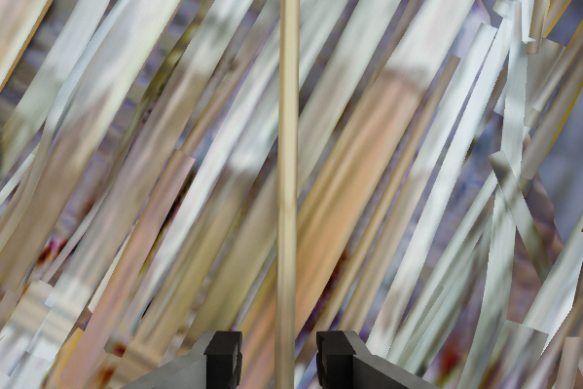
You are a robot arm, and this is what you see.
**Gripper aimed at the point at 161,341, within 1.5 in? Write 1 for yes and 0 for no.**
0

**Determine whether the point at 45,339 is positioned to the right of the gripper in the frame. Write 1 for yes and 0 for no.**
0

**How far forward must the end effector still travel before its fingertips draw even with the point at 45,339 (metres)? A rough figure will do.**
around 0.01 m

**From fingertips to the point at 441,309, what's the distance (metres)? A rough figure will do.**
around 0.07 m

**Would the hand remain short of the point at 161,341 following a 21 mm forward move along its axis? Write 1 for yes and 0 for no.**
0

